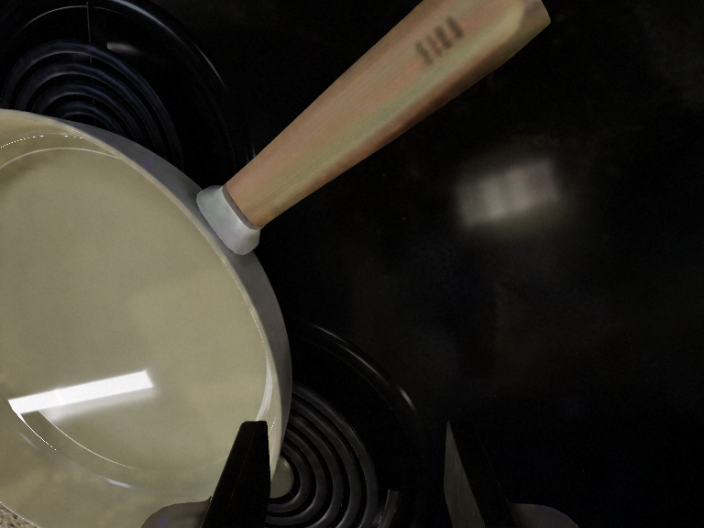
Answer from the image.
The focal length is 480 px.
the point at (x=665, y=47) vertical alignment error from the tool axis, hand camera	Up 4.6 inches
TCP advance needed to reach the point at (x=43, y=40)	8.0 inches
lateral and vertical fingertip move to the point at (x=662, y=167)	Right 5.5 inches / up 2.6 inches
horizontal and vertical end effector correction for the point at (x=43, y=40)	Left 7.4 inches / up 5.4 inches
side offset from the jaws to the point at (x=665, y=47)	Right 5.2 inches
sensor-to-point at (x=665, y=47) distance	8.1 inches
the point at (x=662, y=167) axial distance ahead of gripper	4.4 inches
